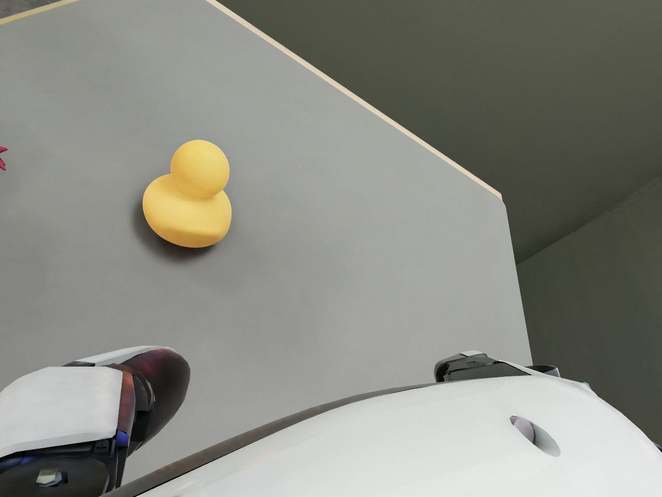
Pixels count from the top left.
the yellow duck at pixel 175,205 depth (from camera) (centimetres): 26.7
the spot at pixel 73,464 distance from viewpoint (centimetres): 6.5
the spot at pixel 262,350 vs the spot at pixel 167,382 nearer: spot at pixel 167,382
